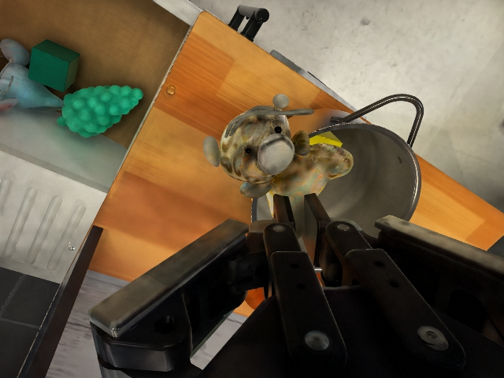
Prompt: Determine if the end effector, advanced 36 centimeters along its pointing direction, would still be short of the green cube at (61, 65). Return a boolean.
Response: False

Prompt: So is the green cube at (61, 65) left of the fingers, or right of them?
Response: Left

